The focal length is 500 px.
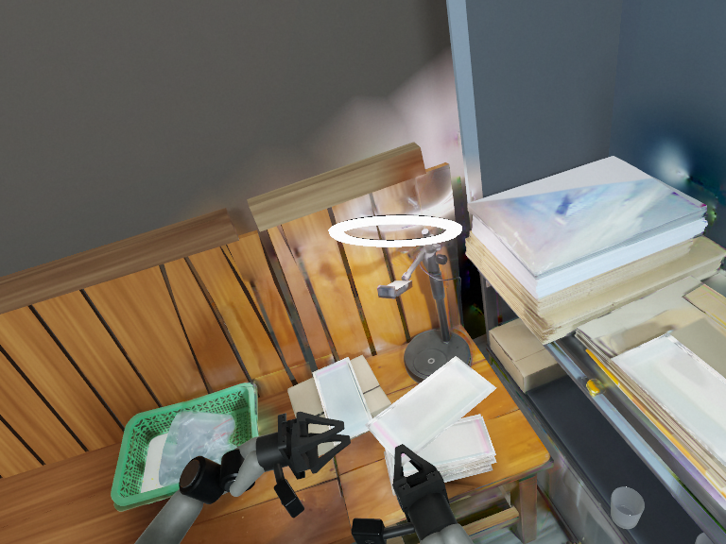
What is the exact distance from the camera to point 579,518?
1.090 meters

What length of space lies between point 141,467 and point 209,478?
1.514ft

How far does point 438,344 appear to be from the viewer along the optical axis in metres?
1.242

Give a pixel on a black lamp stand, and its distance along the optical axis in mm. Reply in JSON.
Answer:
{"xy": [397, 286], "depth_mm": 956}

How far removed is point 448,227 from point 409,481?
407 millimetres

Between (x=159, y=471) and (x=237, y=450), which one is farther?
(x=159, y=471)

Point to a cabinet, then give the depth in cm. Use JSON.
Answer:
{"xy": [695, 513], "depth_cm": 63.0}

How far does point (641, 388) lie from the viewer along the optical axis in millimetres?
700

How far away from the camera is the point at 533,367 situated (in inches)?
43.55

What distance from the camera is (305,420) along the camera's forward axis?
0.811m

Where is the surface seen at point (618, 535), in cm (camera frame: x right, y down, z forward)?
(47.6, 49.0, 92.8)

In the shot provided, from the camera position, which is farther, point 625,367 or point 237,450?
point 237,450

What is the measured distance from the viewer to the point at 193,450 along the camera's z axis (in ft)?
3.669

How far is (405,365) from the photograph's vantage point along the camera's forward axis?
1222 millimetres

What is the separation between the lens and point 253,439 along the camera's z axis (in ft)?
2.712

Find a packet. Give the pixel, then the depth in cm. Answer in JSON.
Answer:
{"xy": [419, 412], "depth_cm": 81.5}

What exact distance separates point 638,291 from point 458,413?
0.369 meters

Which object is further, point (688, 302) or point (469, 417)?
point (469, 417)

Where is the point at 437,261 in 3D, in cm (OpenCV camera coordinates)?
(15.8, -2.3, 105.9)

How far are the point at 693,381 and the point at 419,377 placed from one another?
1.976 feet
